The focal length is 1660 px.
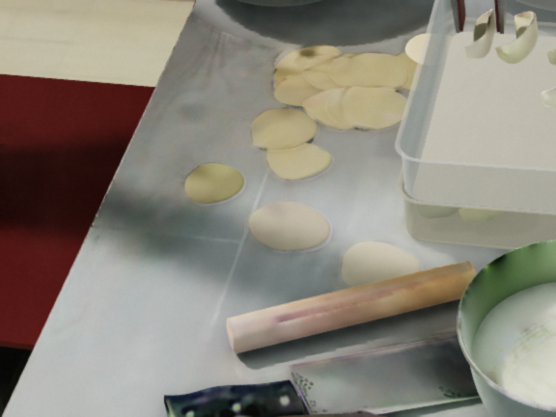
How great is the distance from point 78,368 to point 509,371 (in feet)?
1.16

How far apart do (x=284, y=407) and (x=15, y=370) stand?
0.97m

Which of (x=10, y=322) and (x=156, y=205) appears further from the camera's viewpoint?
(x=10, y=322)

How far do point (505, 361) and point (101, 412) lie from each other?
0.32m

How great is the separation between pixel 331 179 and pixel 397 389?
274mm

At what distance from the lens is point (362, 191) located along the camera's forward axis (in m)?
1.51

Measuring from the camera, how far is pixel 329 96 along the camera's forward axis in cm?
161.8

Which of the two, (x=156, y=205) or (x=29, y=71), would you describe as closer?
(x=156, y=205)

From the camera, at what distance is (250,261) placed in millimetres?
1452

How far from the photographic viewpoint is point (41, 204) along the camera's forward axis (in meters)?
2.27

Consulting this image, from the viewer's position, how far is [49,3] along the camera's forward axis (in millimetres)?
3243

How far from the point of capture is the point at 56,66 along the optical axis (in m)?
3.08

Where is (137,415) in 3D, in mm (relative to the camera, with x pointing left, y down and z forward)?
(112, 165, 1324)

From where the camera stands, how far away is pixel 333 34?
170.2 centimetres

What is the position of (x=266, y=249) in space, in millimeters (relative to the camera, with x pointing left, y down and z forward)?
(10, 36, 1462)

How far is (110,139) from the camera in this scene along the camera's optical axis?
2.37 m

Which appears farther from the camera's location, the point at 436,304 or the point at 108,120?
the point at 108,120
